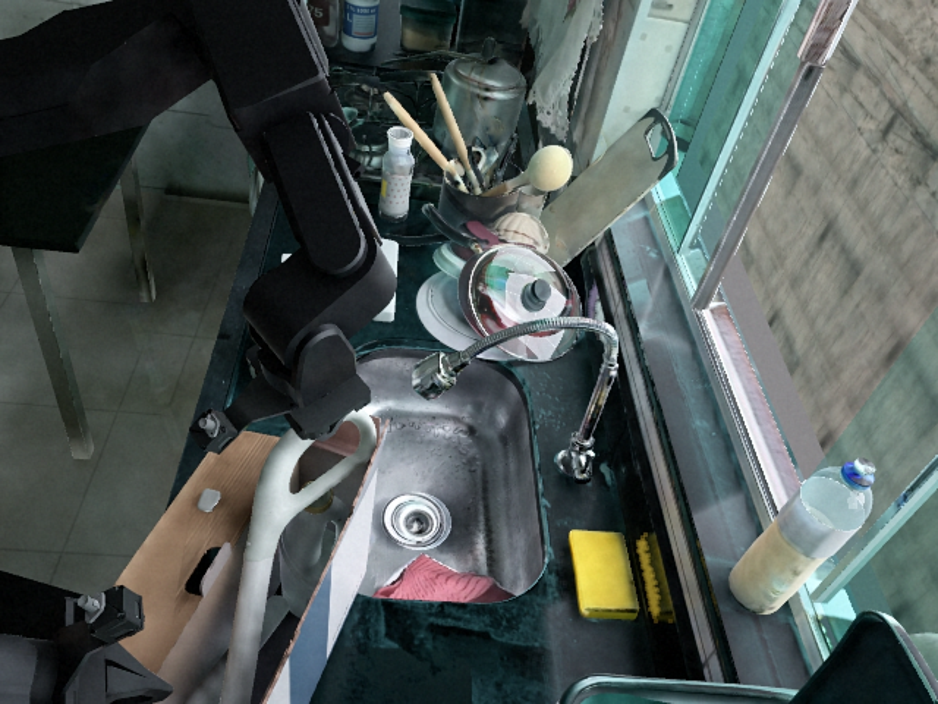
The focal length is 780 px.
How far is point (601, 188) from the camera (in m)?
1.383
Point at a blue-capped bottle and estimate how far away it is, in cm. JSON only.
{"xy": [828, 514], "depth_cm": 70.0}
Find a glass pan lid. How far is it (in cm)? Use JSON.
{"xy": [488, 280], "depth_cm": 125.9}
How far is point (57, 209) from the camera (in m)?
1.575
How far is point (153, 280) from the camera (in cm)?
248.9
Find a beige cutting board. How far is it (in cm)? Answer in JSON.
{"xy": [582, 209], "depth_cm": 140.2}
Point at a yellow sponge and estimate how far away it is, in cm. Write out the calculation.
Pixel: (595, 596)
Opposite edges: (596, 531), (610, 618)
Size in pixels = √((610 − 596)² + (618 − 531)²) = 88 px
Actual size ≈ 11.2 cm
Depth = focal length × actual size / size in pixels = 780 × 11.2 / 88 = 99.3 cm
